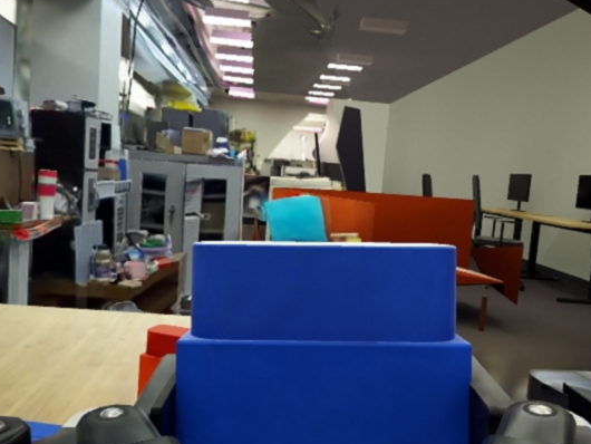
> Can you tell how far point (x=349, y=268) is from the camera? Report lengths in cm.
13.1 cm.
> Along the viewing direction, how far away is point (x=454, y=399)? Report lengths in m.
0.129 m.
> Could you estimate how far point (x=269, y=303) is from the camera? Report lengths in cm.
13.1 cm.
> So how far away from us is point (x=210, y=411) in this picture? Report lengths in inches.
5.1 in.
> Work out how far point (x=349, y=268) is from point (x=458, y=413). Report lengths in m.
0.038 m.
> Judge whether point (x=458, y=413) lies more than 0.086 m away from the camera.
Yes.
